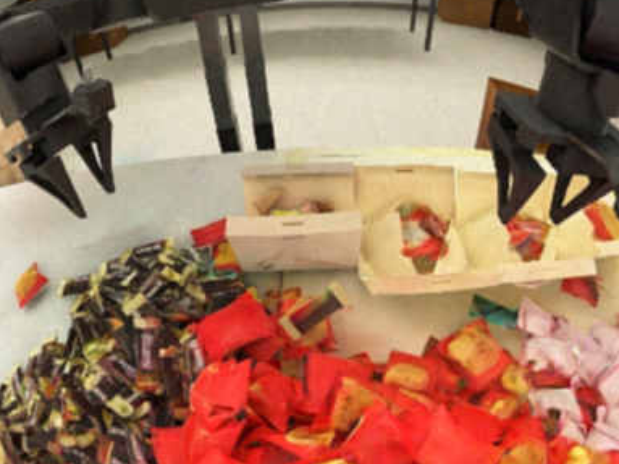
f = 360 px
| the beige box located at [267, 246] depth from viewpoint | 35.2 cm. |
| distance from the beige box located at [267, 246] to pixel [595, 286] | 38.7 cm. |
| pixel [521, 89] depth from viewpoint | 121.9 cm. |
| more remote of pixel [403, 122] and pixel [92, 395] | Pixel [403, 122]. |
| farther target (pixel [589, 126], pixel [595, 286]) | Pixel [595, 286]. |
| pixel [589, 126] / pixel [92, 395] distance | 43.5 cm. |
